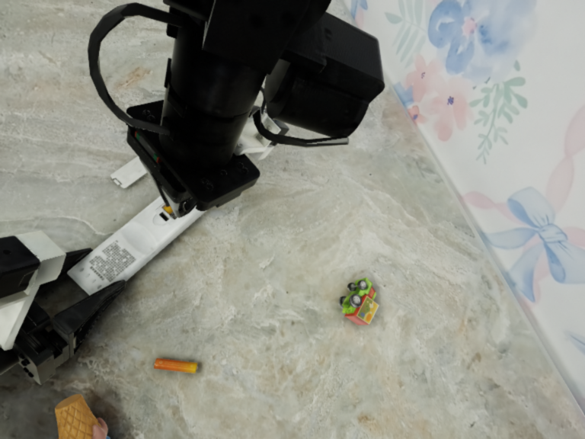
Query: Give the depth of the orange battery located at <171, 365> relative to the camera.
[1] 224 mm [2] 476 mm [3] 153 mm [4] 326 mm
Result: 4
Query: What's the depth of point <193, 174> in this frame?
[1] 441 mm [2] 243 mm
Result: 2
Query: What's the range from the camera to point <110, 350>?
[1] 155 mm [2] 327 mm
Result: 2
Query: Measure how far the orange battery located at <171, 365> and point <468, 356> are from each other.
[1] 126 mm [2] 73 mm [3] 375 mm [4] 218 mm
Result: 3
